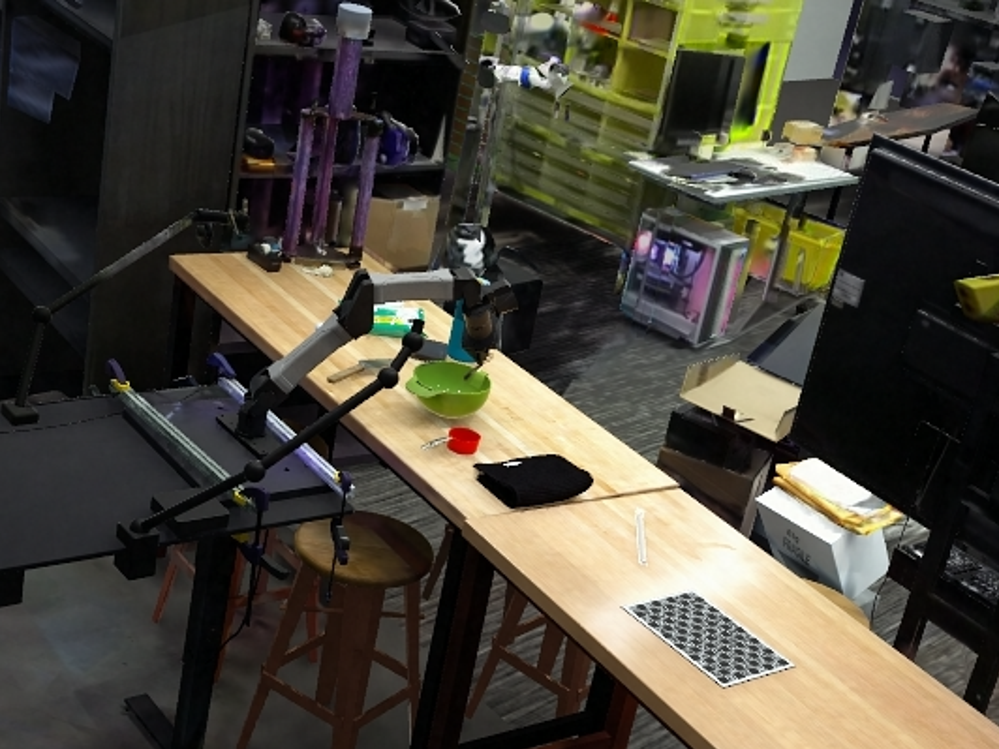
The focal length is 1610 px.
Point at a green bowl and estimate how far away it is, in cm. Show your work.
Location: (468, 398)
Endpoints: (413, 377), (486, 401)
Span in pixels = √((486 - 413)² + (401 - 377)²) = 77 px
Real span ≈ 18.1 cm
Depth = focal length × real span / span in pixels = 1610 × 18.1 / 77 = 378.5 cm
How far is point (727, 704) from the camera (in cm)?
294.6
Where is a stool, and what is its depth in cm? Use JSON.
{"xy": [361, 601], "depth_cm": 377.3}
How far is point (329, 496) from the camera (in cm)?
351.3
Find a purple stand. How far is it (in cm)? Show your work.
Location: (340, 91)
Endpoints: (321, 260), (358, 5)
Span in pixels = √((358 - 321)² + (260 - 5)²) = 258 px
Real span ≈ 70.9 cm
Depth = focal length × real span / span in pixels = 1610 × 70.9 / 258 = 442.4 cm
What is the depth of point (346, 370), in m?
3.93
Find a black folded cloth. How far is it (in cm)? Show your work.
Location: (530, 485)
Endpoints: (485, 488), (589, 472)
Span in pixels = √((589 - 485)² + (488 - 472)²) = 105 px
Real span ≈ 23.6 cm
Depth = focal length × real span / span in pixels = 1610 × 23.6 / 105 = 361.9 cm
